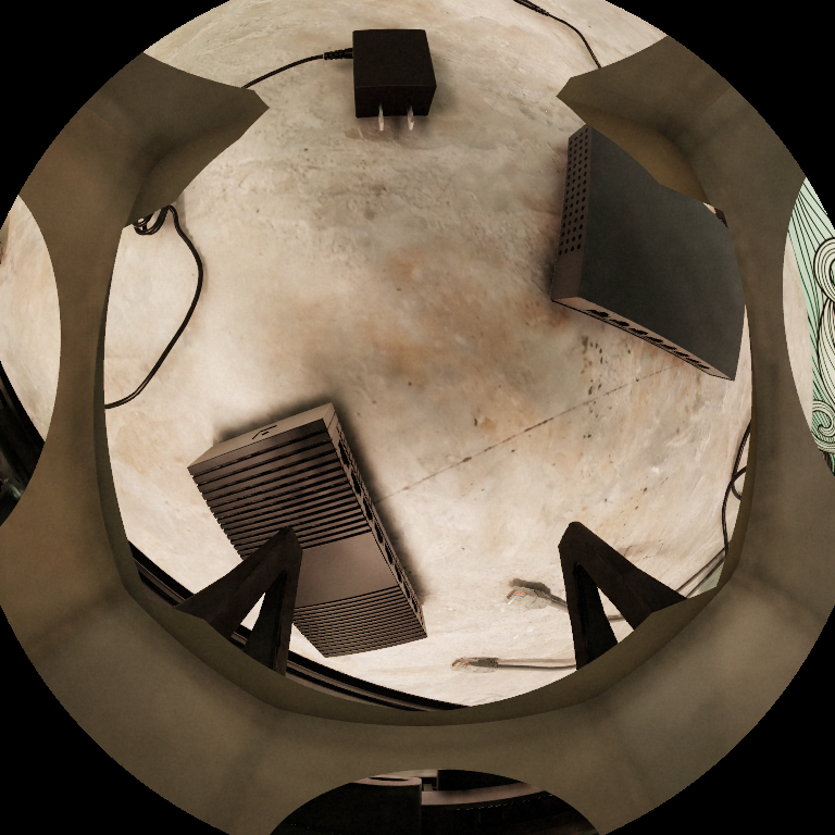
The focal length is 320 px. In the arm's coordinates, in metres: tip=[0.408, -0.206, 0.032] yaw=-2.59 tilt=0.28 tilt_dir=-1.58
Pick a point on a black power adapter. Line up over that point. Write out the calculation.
Black power adapter: pixel (404, 64)
Going straight down, the gripper lands at: (412, 479)
Error right in the picture ≈ -0.001 m
Error up in the picture ≈ 0.195 m
Picture right, in the arm's axes = (cos(yaw), sin(yaw)) = (cos(-2.59), sin(-2.59)) = (-0.852, -0.524)
Picture up, in the arm's axes = (-sin(yaw), cos(yaw)) = (0.524, -0.852)
Move = error right × picture right + error up × picture up = -0.001 × (-0.852, -0.524) + 0.195 × (0.524, -0.852) = (0.103, -0.166) m
New position = tip + move = (0.408, -0.206) + (0.103, -0.166) = (0.511, -0.372) m
Length of the move = √(0.103² + (-0.166)²) = 0.195 m
Lined up to begin with (within 0.02 m)? 0.195 ≥ 0.02, so no
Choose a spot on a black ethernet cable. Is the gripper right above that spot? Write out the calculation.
Black ethernet cable: pixel (735, 493)
Going straight down, the gripper lands at: (412, 479)
Error right in the picture ≈ 0.344 m
Error up in the picture ≈ -0.074 m
Picture right, in the arm's axes = (cos(yaw), sin(yaw)) = (cos(-2.59), sin(-2.59)) = (-0.852, -0.524)
Picture up, in the arm's axes = (-sin(yaw), cos(yaw)) = (0.524, -0.852)
Move = error right × picture right + error up × picture up = 0.344 × (-0.852, -0.524) + (-0.074) × (0.524, -0.852) = (-0.332, -0.117) m
New position = tip + move = (0.408, -0.206) + (-0.332, -0.117) = (0.076, -0.323) m
Length of the move = √((-0.332)² + (-0.117)²) = 0.352 m
Lined up (within 0.02 m)? 0.352 ≥ 0.02, so no
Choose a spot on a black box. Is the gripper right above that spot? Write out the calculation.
Black box: pixel (268, 496)
Going straight down, the gripper lands at: (412, 479)
Error right in the picture ≈ -0.062 m
Error up in the picture ≈ 0.010 m, after correcting for the viewing angle (in raw pixels, the point is below the landing spot)
Picture right, in the arm's axes = (cos(yaw), sin(yaw)) = (cos(-2.59), sin(-2.59)) = (-0.852, -0.524)
Picture up, in the arm's axes = (-sin(yaw), cos(yaw)) = (0.524, -0.852)
Move = error right × picture right + error up × picture up = -0.062 × (-0.852, -0.524) + 0.010 × (0.524, -0.852) = (0.058, 0.024) m
New position = tip + move = (0.408, -0.206) + (0.058, 0.024) = (0.466, -0.182) m
Length of the move = √(0.058² + 0.024²) = 0.063 m
Lined up (within 0.02 m)? 0.063 ≥ 0.02, so no
